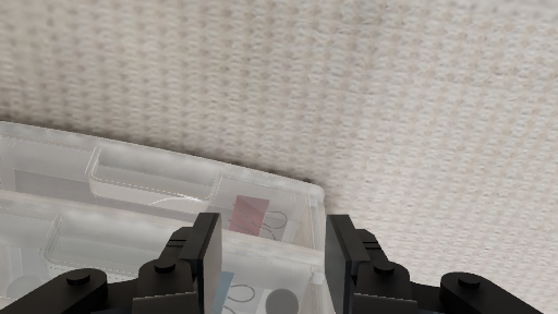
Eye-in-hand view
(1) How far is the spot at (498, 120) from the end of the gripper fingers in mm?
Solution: ~196 millimeters
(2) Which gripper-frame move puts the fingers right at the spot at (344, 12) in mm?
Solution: right 38 millimeters, up 79 millimeters and forward 117 millimeters
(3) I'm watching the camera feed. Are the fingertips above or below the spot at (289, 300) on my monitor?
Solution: above
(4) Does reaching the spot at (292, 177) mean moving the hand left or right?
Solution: right
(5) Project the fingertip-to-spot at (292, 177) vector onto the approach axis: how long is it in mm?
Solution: ~157 millimeters
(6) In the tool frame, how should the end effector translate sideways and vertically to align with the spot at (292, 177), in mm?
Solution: right 13 millimeters and down 22 millimeters
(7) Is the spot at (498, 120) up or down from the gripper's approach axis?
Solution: up
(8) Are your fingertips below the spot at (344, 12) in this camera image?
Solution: yes
